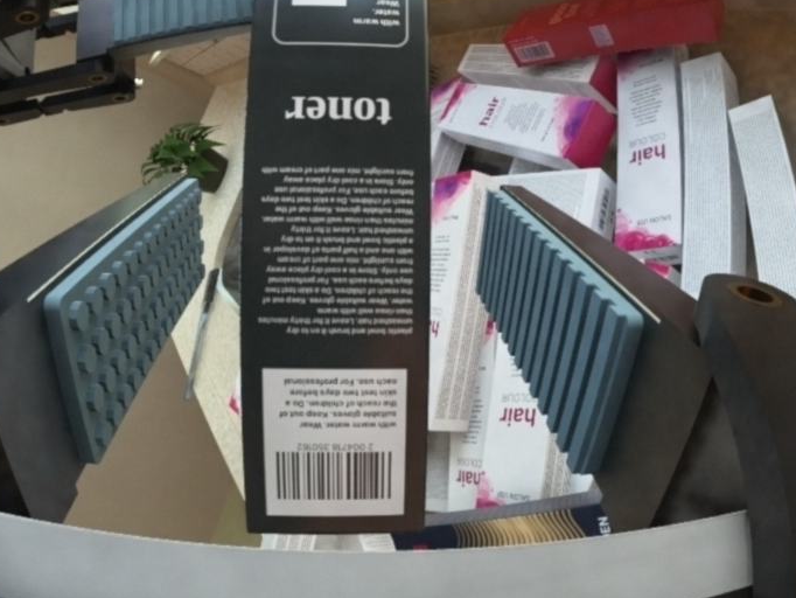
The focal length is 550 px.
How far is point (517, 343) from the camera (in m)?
0.09
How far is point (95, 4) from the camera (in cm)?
13.8
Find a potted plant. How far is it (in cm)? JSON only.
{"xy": [204, 161], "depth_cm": 111.9}
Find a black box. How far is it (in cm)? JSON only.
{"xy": [337, 470], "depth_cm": 11.4}
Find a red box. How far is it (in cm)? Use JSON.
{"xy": [573, 22], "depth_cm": 32.8}
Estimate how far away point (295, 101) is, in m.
0.11
